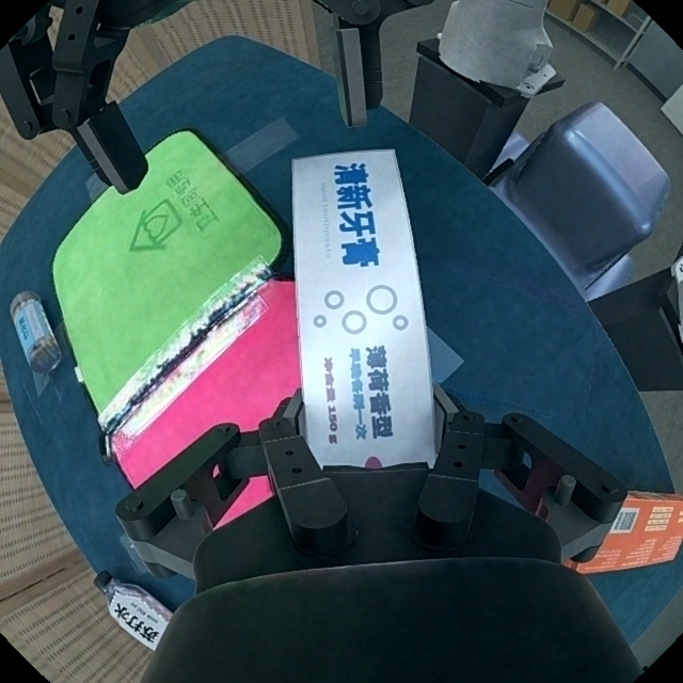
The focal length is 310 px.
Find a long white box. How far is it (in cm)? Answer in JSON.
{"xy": [364, 283], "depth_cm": 13.6}
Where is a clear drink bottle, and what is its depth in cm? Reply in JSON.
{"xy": [136, 603], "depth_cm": 20.3}
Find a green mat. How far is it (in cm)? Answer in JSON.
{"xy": [133, 298], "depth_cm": 28.6}
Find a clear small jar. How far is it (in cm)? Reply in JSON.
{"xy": [49, 351], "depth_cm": 26.1}
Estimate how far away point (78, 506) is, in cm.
26.1
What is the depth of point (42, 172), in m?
0.517
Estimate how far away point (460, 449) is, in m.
0.077
